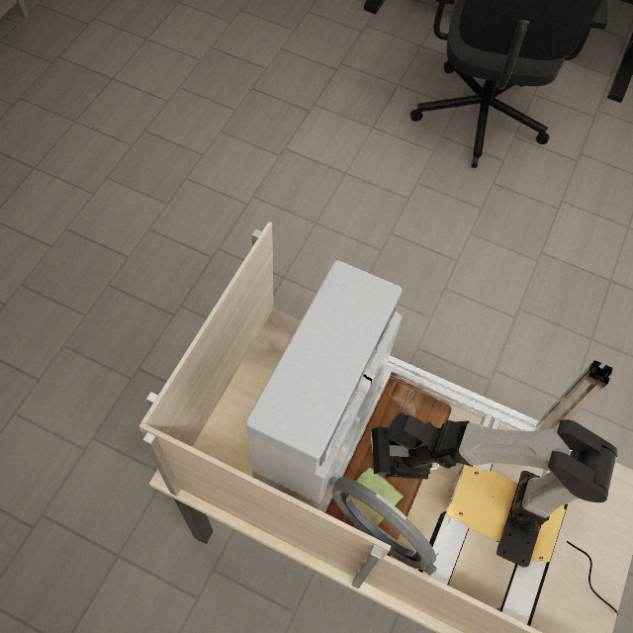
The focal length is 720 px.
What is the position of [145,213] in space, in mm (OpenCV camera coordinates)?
(-725, -440, 3068)

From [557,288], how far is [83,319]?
191.6cm

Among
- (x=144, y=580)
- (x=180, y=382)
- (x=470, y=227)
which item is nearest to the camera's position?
(x=180, y=382)

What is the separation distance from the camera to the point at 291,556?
1728 mm

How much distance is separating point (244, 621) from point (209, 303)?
1.190 metres

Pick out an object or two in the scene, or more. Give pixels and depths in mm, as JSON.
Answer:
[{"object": "washing machine door", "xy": [415, 547], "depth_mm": 1326}]

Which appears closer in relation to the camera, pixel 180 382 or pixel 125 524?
pixel 180 382

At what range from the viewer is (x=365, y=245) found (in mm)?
3040

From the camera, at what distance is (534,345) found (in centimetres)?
285.2

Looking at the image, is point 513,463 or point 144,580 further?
point 144,580

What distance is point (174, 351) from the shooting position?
2.771 m

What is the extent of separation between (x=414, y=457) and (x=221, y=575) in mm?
1224

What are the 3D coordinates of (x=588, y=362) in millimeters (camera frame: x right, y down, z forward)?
(1068, 180, 2828)

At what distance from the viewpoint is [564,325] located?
2900mm

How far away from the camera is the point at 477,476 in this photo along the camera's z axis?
1.605 meters

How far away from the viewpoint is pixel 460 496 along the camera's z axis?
1582 millimetres

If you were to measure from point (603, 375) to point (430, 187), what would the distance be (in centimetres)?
191.9

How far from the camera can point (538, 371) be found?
280.0cm
